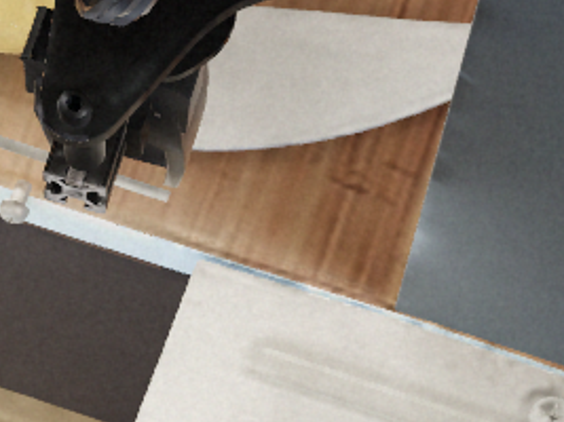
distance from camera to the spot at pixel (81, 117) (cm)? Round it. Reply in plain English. Depth: 48 cm.
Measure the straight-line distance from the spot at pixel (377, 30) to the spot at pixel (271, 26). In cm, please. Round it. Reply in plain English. About 2 cm.
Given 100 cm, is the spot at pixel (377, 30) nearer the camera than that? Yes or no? yes
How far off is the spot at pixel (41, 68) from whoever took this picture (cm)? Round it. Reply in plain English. It's about 50 cm away.
